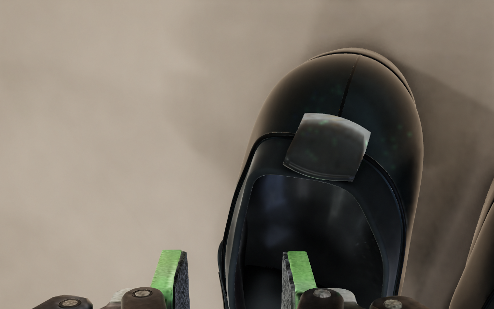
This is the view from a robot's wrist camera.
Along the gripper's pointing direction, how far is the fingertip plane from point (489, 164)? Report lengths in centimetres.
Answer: about 6.2 cm
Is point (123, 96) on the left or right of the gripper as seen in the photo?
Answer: left
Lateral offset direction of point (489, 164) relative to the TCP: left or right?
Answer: right
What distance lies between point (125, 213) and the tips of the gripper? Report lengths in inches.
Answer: about 5.8 in
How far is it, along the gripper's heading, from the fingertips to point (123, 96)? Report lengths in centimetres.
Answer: about 11.0 cm
